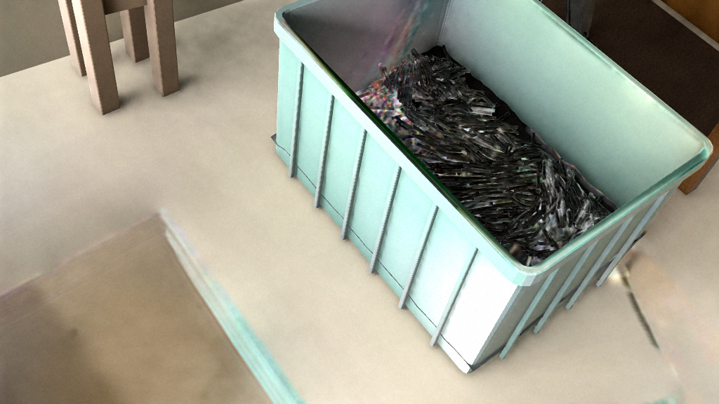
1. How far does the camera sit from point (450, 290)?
Roughly 116 centimetres
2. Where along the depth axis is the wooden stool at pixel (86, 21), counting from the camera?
Roughly 132 centimetres
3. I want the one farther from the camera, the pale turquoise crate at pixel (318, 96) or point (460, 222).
The pale turquoise crate at pixel (318, 96)
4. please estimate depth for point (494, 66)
Roughly 149 centimetres
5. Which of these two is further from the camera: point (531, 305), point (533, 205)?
Point (533, 205)
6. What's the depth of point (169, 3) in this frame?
Roughly 139 centimetres
